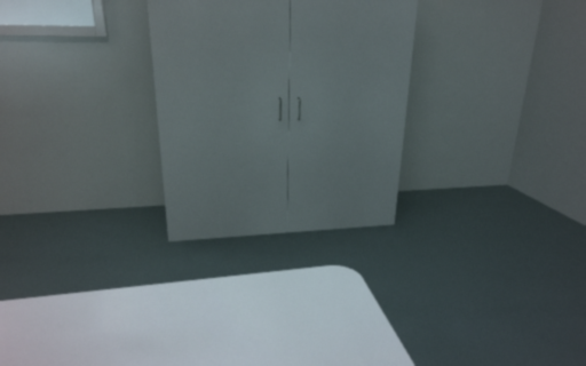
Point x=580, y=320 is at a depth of 1.66 metres.
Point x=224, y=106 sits 2.02 metres from the camera.
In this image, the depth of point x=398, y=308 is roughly 1.71 metres.
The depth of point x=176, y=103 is 1.98 metres.
